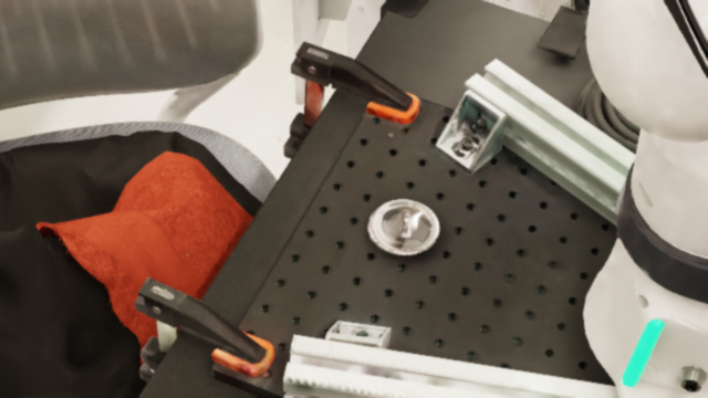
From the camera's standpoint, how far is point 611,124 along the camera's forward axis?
1.362 metres

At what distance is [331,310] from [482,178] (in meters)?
0.173

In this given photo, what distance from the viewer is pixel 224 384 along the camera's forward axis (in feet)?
4.019

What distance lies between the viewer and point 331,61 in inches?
53.77

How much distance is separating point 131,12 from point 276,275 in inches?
16.37

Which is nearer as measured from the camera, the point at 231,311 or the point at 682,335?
the point at 682,335

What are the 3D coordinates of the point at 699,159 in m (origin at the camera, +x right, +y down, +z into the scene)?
(0.203, -0.023, 1.002)

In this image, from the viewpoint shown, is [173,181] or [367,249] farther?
[173,181]

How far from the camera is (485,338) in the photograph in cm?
123.8

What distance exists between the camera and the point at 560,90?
1.413 m

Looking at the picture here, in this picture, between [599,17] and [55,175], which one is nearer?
[599,17]

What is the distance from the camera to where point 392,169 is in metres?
1.338

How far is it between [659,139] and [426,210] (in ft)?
1.023

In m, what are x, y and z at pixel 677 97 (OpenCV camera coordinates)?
(0.164, -0.051, 0.866)

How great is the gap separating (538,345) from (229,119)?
1.262 metres

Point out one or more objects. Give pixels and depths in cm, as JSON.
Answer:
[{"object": "small pot lid", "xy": [404, 217], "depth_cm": 127.7}]

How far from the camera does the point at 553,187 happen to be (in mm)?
1330

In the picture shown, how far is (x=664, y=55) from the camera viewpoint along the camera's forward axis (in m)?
0.858
